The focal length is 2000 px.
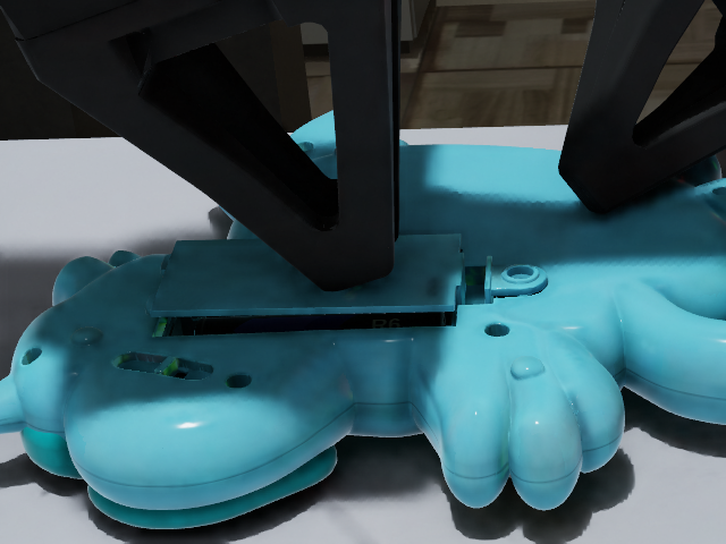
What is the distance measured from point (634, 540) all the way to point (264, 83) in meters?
0.540

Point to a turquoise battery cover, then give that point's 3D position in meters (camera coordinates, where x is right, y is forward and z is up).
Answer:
[270,291], at (-0.018, 0.391, -0.004)

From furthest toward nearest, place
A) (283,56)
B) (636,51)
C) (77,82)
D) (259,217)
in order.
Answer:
1. (283,56)
2. (636,51)
3. (259,217)
4. (77,82)

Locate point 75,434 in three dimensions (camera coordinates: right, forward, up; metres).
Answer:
(-0.054, 0.373, -0.030)

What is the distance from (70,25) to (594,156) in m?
0.117

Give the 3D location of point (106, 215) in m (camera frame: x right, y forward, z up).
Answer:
(-0.064, 0.498, 0.014)

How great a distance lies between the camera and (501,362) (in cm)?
37.0

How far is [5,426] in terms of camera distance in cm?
38.8

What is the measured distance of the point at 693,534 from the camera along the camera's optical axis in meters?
0.361

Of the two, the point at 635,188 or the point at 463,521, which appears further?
the point at 635,188

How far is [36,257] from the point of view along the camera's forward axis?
0.482m

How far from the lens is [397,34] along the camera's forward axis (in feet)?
1.244

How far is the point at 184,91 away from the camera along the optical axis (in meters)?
0.372

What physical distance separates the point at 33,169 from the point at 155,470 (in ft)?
0.597

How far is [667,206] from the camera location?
1.364 ft

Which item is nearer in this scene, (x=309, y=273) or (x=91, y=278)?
(x=309, y=273)

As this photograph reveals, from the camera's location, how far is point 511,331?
0.379 meters

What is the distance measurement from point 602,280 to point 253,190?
0.235ft
